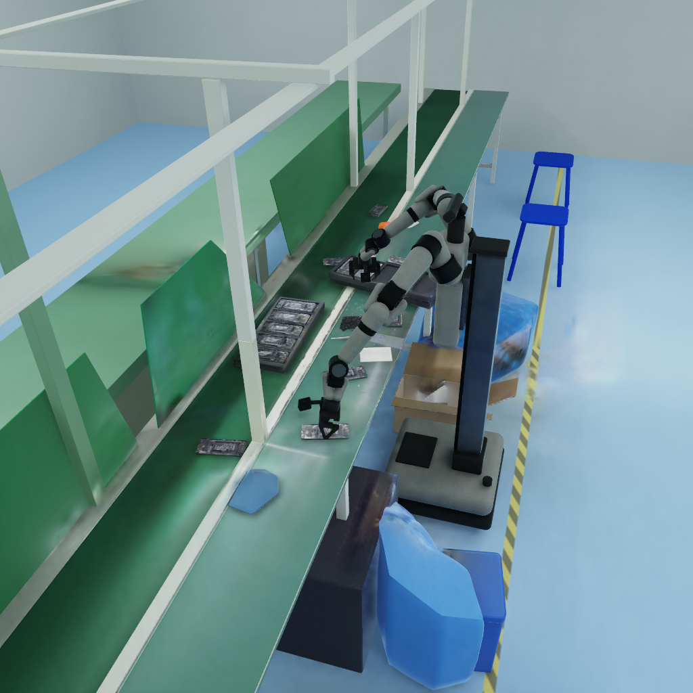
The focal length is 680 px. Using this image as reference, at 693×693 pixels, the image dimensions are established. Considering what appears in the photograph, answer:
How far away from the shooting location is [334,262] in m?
3.39

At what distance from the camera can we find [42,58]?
5.696 ft

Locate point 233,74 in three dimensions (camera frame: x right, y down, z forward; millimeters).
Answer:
(-267, -643, 1609)

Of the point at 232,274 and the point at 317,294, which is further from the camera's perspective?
the point at 317,294

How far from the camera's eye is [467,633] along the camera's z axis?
2097 millimetres

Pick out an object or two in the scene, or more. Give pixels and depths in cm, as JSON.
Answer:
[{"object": "flat blue bag", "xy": [266, 482], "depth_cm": 211.9}, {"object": "tray", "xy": [292, 351], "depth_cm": 271.4}, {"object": "blue plastic bag", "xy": [428, 643], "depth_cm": 212.9}, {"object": "phone", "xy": [208, 444], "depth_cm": 230.8}]

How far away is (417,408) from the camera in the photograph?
125.84 inches

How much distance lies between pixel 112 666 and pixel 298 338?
4.745 feet

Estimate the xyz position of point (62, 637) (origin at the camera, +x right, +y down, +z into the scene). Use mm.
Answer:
(-724, 743, 1733)

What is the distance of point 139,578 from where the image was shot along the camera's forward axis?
187.7 centimetres

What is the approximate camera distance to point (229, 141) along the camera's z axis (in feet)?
4.01

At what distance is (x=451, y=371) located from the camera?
340.4 cm

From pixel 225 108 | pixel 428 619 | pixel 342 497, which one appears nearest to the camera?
pixel 225 108

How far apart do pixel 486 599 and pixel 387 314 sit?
988 millimetres

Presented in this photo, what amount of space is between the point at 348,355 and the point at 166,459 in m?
0.71

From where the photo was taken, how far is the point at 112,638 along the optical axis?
172.8cm

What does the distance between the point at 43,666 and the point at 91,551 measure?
0.35 metres

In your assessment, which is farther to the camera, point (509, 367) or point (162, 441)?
point (509, 367)
